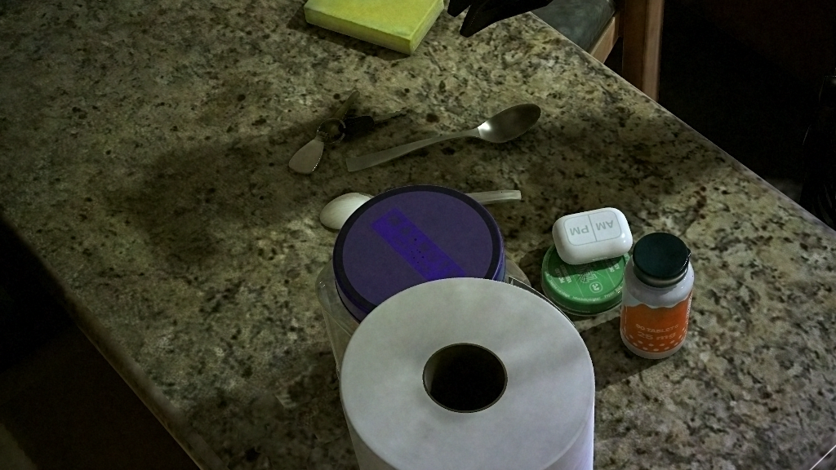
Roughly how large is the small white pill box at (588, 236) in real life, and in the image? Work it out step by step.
Real size ≈ 5.9 cm
Edges: (555, 243), (629, 228)
Apparent size = √((629 - 555)² + (243 - 228)²) = 76 px
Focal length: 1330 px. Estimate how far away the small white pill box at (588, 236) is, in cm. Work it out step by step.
Depth = focal length × real size / apparent size = 1330 × 5.9 / 76 = 103.3 cm
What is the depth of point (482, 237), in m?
0.884
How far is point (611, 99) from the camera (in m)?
1.175
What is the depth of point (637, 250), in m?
0.949
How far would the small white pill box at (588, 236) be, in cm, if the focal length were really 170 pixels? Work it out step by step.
Depth = focal length × real size / apparent size = 170 × 5.9 / 76 = 13.2 cm
